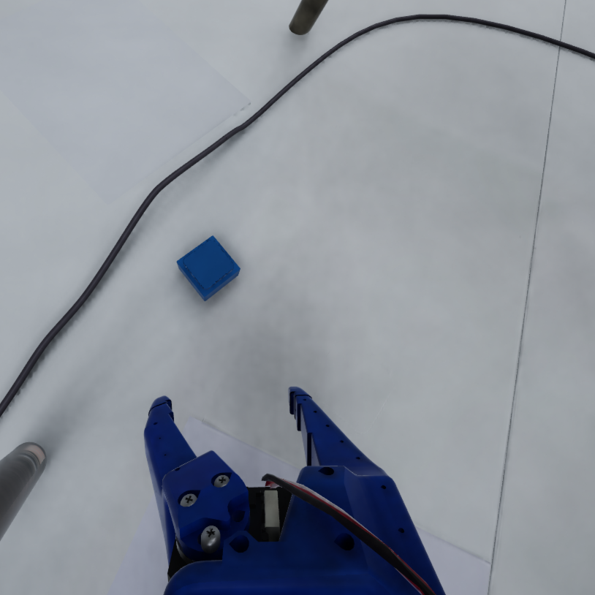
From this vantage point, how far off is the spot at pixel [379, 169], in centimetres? About 29.6 centimetres.
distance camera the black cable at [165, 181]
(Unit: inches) Depth: 8.4 inches.
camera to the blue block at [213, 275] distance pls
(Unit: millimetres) 222 millimetres.
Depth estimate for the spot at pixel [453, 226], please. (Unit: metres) Somewhere near 0.304 metres.
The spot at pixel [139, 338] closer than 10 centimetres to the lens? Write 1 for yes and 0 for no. 0
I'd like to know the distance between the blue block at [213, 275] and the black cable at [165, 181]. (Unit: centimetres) I get 7.4 centimetres.
